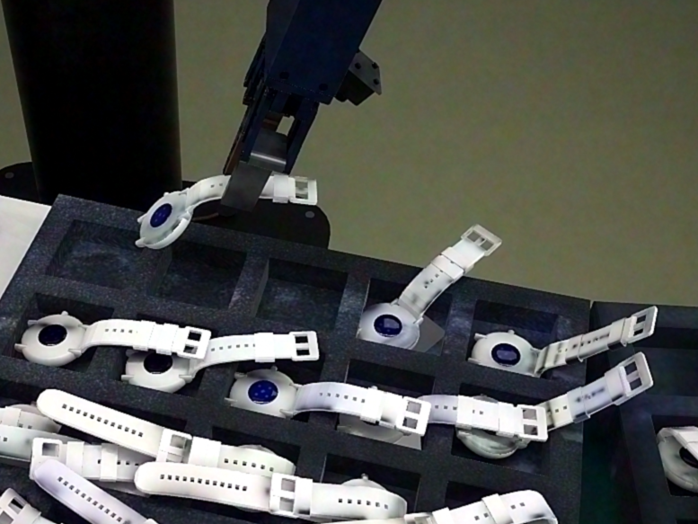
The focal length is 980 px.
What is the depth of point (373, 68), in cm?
58.9
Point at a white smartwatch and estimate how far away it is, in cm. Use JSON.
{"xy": [261, 392], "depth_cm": 64.7}
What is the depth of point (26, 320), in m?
0.685
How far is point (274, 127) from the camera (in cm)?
62.9
